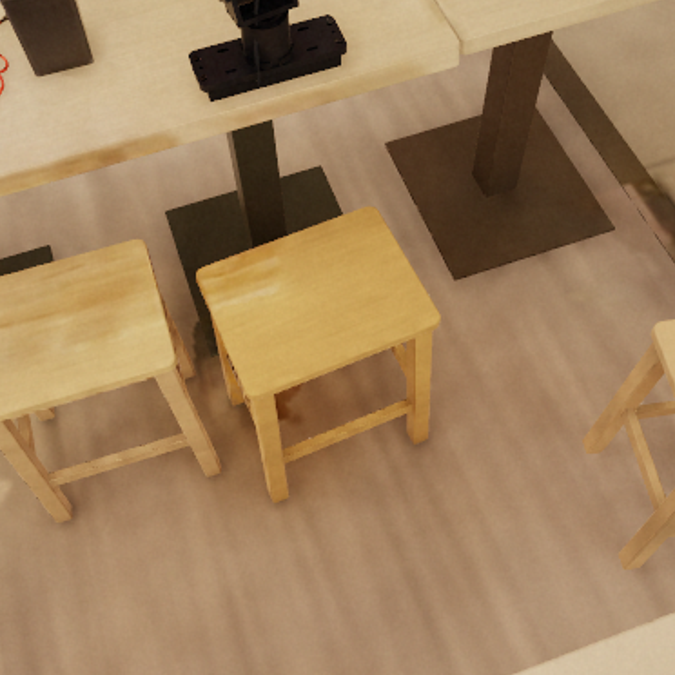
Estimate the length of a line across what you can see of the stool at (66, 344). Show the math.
True size ~ 37.8 cm
Edge pixels: (44, 265), (101, 471)
Apparent size = sqrt((101 - 44)**2 + (471 - 265)**2) = 214 px
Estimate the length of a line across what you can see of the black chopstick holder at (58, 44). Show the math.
True size ~ 8.6 cm
Edge pixels: (16, 37), (83, 21)
Apparent size = sqrt((83 - 16)**2 + (37 - 21)**2) = 69 px
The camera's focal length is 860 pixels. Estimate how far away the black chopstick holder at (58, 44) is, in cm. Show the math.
Depth = focal length * true size / apparent size = 860 * 8.6 / 69 = 107.2 cm
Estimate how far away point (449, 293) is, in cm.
183.5
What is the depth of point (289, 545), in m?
1.583
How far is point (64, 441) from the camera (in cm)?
171.1
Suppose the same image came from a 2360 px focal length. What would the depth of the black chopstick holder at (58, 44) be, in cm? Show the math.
Depth = focal length * true size / apparent size = 2360 * 8.6 / 69 = 294.1 cm
